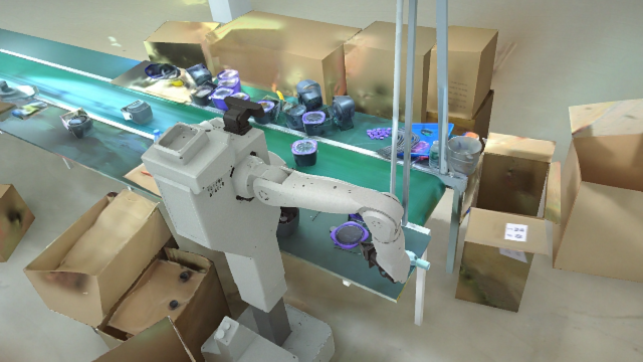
Q1. I need to know if the cardboard box at [65, 291] is closer than 3 metres to the camera. Write 1 for yes and 0 for no.
A1. 1

Q2. From where this photo was taken, how far away is point [530, 159] (metres)? Leave out the unit.
A2. 2.51

Q3. If I drew a straight line from the cardboard box at [65, 291] to point [217, 229], how long would it be (metres)? Leave out the unit.
A3. 1.22

Q4. Find the depth of point [217, 229]. Report lengths in metres. Leave out the unit.
A4. 1.64

Q5. Quick sanity check: point [445, 78] more than 3.1 metres out from the camera? Write 1 for yes and 0 for no.
A5. 0

Q6. please estimate depth for point [463, 75]
Report lengths in metres. Leave out the unit.
A6. 2.93

